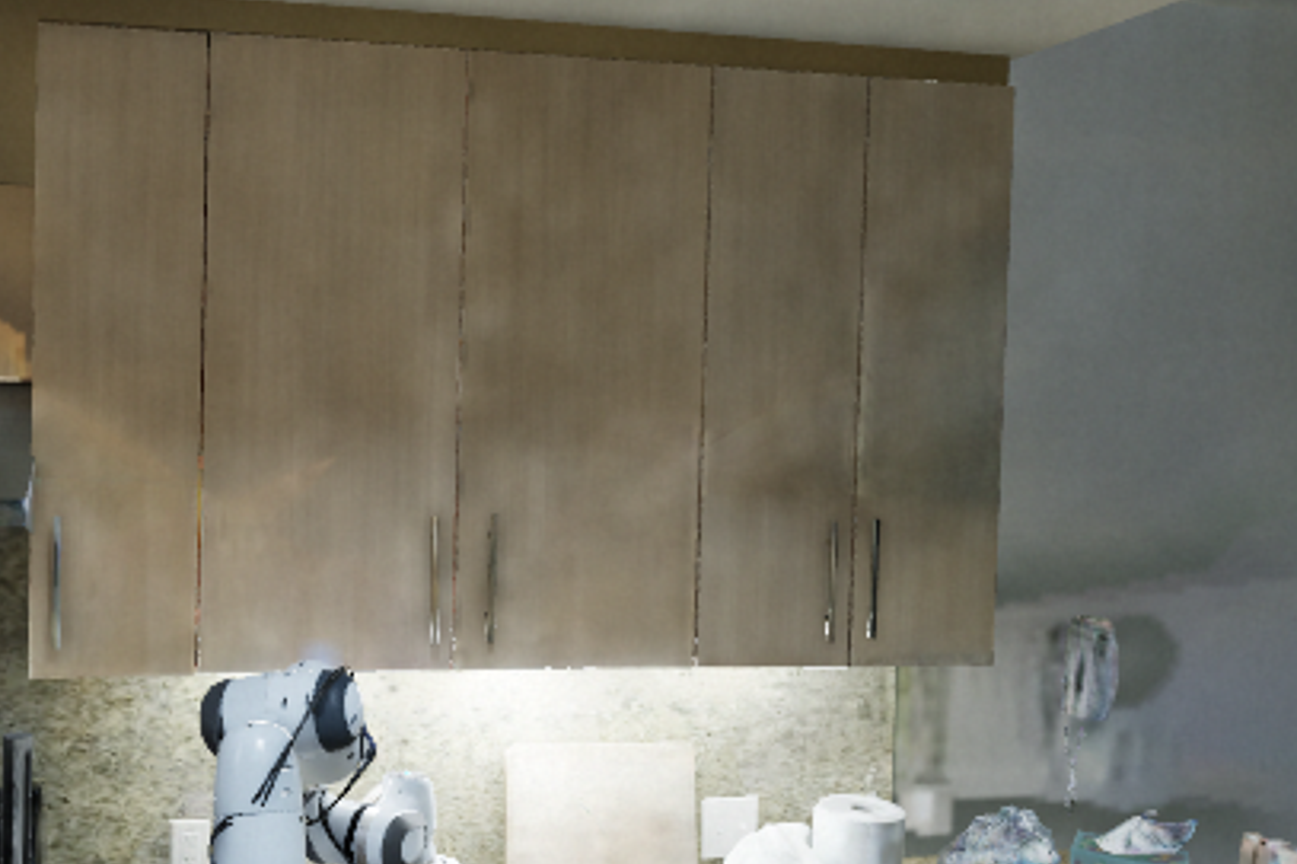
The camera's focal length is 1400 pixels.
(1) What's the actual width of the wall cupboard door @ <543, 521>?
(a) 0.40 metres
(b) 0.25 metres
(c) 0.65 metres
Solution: a
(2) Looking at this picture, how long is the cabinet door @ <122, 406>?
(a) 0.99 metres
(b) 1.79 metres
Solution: a
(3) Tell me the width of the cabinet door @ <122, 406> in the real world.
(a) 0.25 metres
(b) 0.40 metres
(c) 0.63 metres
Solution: a
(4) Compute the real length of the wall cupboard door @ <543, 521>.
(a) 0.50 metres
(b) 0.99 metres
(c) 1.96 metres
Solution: b
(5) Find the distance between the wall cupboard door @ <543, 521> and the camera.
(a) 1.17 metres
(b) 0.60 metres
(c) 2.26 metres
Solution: c
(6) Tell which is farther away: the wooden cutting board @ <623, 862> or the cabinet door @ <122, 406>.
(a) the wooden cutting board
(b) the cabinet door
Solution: a
